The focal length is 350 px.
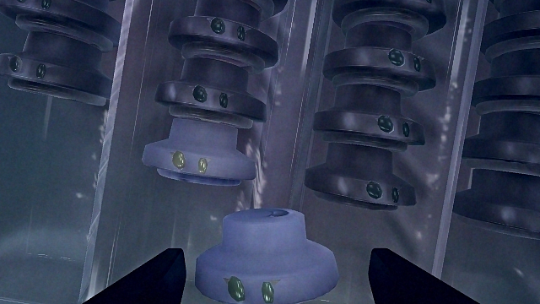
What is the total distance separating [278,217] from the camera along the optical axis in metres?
0.093

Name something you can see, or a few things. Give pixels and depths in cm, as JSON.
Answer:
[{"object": "pale lavender flanged component", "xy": [261, 245], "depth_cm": 8.7}, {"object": "dark round flanged component", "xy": [40, 59], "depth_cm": 10.8}, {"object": "black round flanged components", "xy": [372, 188], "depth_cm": 10.4}]

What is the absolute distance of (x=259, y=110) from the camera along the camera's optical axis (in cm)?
11.5

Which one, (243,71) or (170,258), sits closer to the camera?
(170,258)

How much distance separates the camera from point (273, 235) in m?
0.088

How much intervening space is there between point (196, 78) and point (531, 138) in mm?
110

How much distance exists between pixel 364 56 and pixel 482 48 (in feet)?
0.184

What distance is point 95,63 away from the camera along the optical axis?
4.89 inches

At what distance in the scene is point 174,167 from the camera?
105mm

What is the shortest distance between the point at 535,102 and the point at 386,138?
50 mm

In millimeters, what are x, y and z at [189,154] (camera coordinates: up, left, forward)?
(-1, 24, 106)

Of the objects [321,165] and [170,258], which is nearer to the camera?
[170,258]

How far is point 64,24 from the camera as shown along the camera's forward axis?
4.38 inches

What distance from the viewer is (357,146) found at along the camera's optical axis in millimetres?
115

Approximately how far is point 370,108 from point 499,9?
0.072m

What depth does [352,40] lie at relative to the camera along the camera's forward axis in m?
0.119

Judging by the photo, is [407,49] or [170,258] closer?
[170,258]

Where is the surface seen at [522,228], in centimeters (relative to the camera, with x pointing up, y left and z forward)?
(-2.3, -7.7, 10.6)
